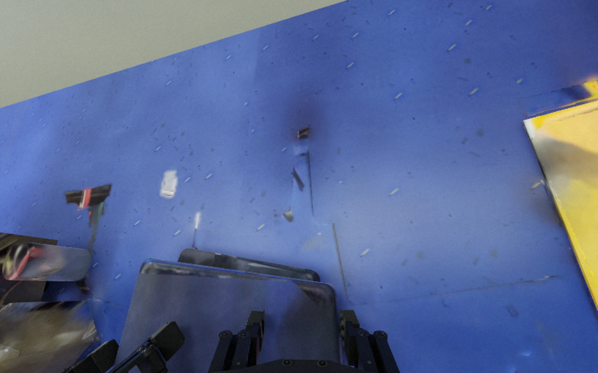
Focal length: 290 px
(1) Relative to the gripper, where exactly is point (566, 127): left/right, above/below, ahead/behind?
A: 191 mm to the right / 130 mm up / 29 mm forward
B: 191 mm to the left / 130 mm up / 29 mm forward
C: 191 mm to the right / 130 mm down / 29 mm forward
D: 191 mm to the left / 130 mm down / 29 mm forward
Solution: A
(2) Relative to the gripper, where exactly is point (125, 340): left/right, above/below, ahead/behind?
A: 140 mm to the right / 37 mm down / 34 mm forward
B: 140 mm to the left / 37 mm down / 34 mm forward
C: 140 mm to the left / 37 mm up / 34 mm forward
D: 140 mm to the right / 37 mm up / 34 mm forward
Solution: B
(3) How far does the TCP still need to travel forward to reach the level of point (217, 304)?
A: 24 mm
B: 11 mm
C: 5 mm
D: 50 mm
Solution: A
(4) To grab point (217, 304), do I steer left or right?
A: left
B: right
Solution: A
